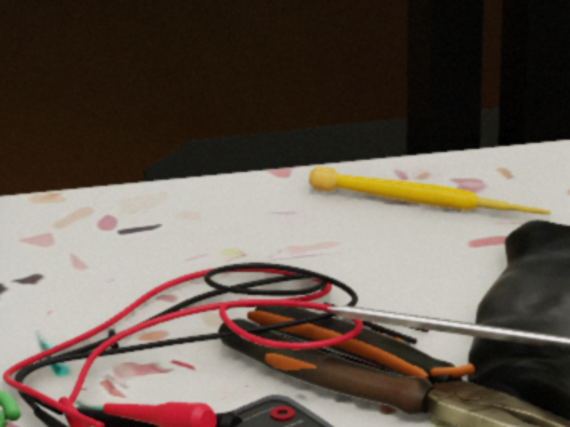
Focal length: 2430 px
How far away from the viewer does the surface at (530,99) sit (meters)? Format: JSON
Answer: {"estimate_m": 2.3}
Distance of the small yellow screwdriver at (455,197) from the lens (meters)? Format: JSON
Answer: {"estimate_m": 1.4}
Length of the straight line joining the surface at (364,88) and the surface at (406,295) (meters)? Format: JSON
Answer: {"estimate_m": 2.1}
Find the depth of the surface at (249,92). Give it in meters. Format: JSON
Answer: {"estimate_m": 3.4}
